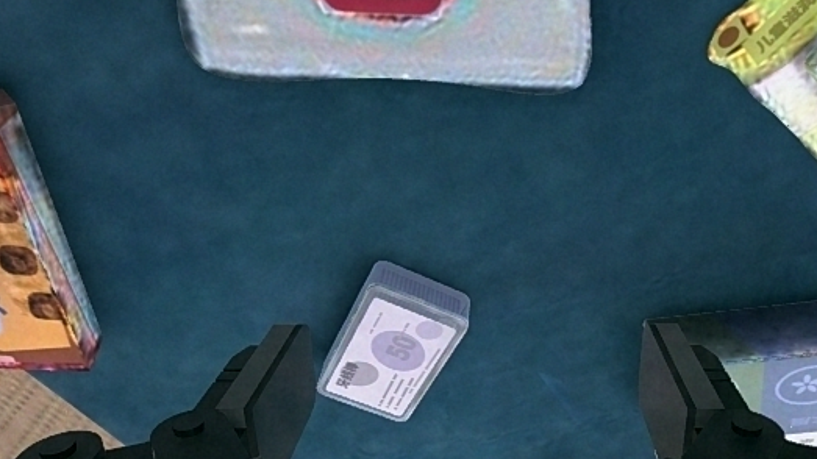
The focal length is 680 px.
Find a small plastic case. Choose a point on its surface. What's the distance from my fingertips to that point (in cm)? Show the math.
Where the fingertips would meet: at (477, 353), depth ≈ 16.1 cm
Small plastic case: at (425, 323), depth ≈ 36.2 cm
Forward = object depth - fingertip depth = 36.2 - 16.1 = 20.1 cm
Right of the fingertips ≈ -3.4 cm
Down from the fingertips ≈ 0.9 cm
Straight-line distance = √(forward² + right² + down²) = √(20.1² + (-3.4)² + 0.9²) = 20.4 cm
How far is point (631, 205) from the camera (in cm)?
34.5
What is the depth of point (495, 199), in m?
0.344
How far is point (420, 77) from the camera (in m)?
0.299
